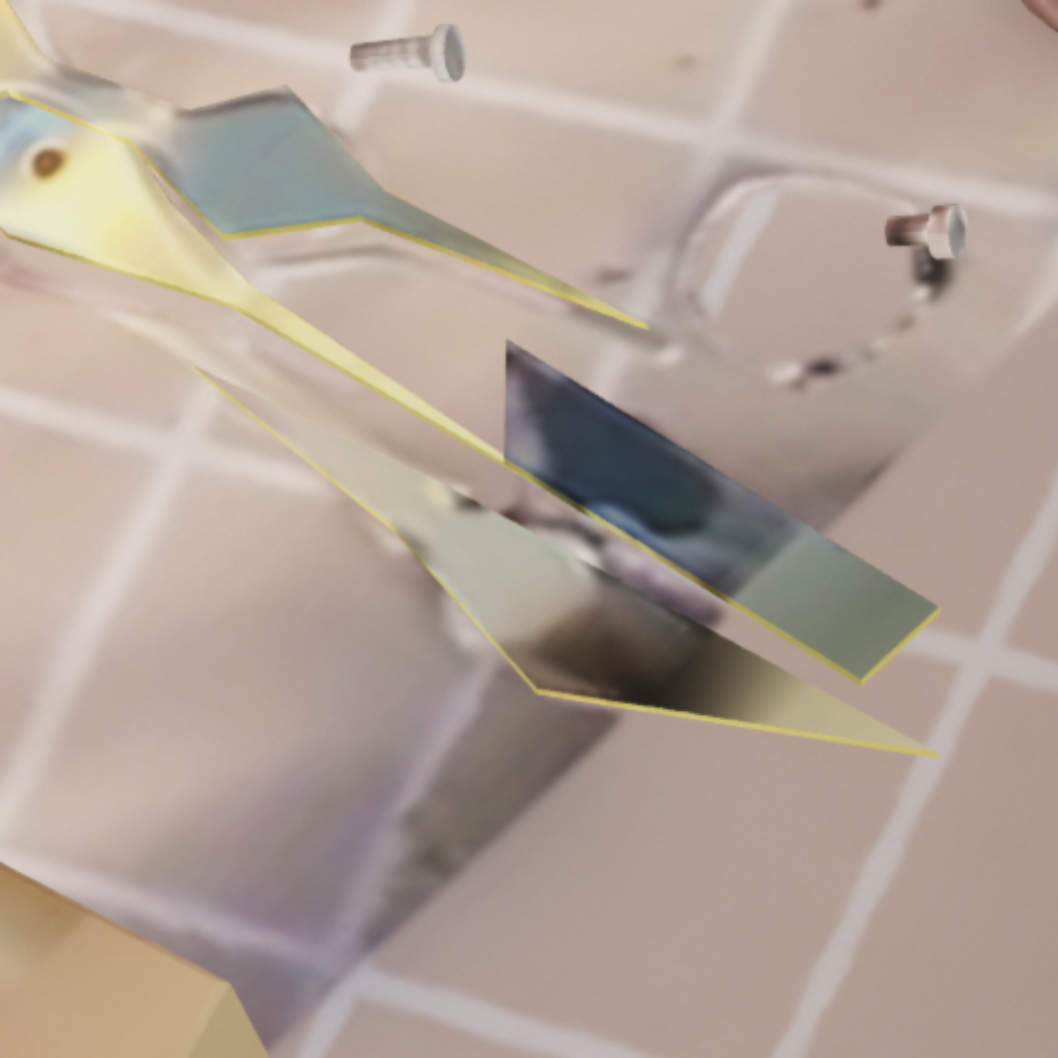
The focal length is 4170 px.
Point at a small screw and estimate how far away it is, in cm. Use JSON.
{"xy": [379, 57], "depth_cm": 43.9}
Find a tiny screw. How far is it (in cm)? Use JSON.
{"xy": [948, 230], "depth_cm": 41.1}
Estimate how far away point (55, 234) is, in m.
0.439
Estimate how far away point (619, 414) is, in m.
0.413
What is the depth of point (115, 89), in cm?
44.4
